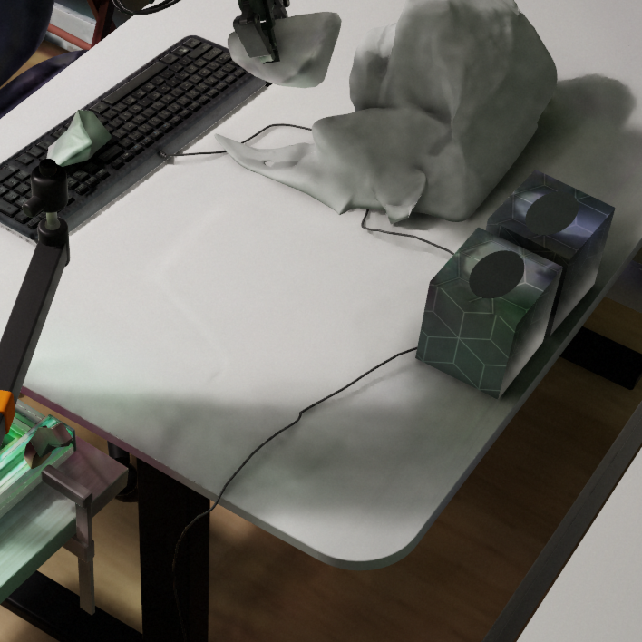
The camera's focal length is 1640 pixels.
For this image, determine the depth of the tissue at 308,65. (in centimetres) Don't use digits. -> One hundred ninety-six centimetres.
depth from camera for the crumpled towel at 432,113
(in centimetres) Don't use digits. -> Two hundred ten centimetres.
What is the depth value of pixel 318,551, in centimetres? Don't use digits. -> One hundred seventy-three centimetres.
